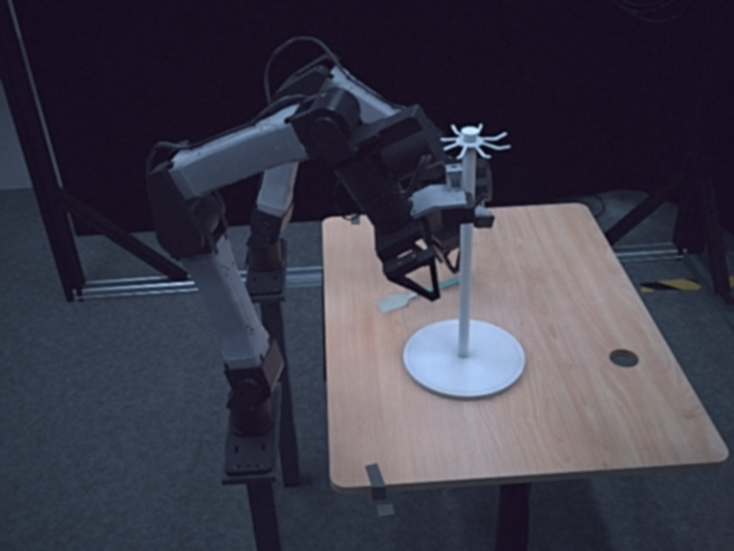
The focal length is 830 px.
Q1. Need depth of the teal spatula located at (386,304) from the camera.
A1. Around 1.58 m

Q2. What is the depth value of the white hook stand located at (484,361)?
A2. Around 1.42 m

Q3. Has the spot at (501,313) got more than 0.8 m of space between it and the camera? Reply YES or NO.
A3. YES

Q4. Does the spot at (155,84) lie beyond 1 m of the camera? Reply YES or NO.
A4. YES

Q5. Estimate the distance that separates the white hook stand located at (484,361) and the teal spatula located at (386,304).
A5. Around 0.25 m

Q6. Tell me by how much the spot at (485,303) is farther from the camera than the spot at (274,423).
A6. Around 0.27 m

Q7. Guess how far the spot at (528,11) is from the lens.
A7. Around 2.70 m

